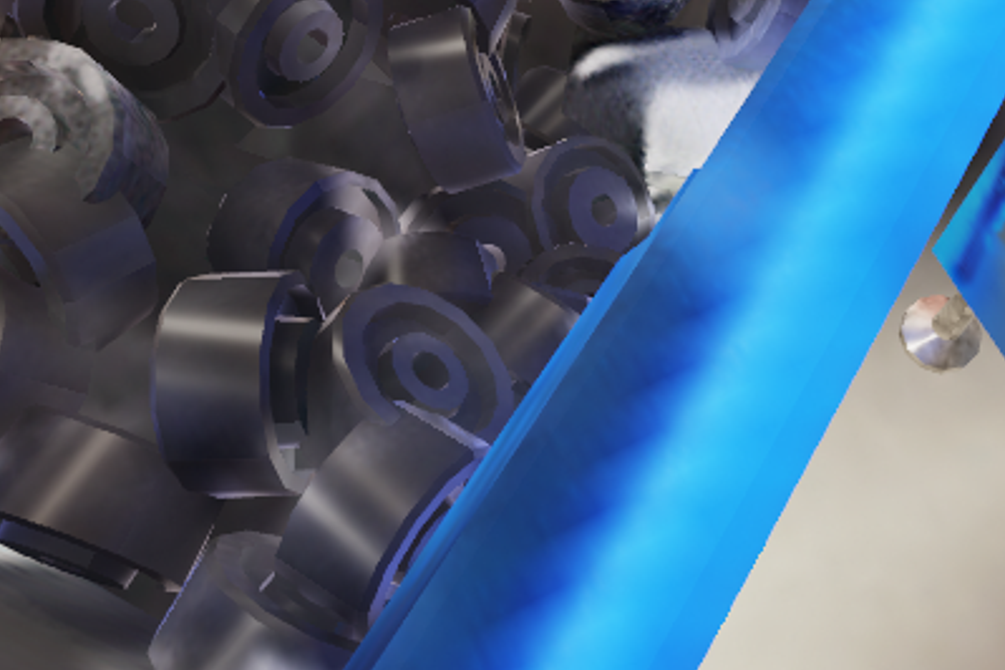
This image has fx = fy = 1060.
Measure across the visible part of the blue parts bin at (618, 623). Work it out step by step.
Actual size ≈ 1.9 cm
Edge pixels: (640, 262), (843, 395)
Apparent size = √((843 − 640)² + (395 − 262)²) = 243 px
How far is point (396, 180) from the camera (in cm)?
18.2
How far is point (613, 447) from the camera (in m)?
0.076
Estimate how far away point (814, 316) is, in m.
0.080
